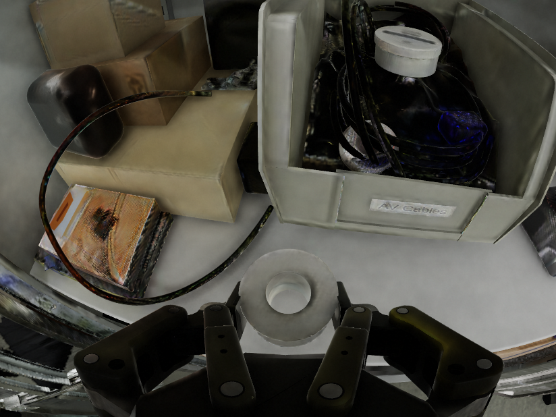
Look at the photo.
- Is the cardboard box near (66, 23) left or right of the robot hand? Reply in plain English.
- Compared with the jaws, the cardboard box near (66, 23) is off to the left.
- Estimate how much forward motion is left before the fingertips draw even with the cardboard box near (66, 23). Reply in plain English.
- Only counting the approach direction, the cardboard box near (66, 23) is forward of the fingertip plane by 0.4 inches.
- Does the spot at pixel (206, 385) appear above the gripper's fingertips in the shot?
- No.
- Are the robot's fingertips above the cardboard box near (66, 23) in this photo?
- No.
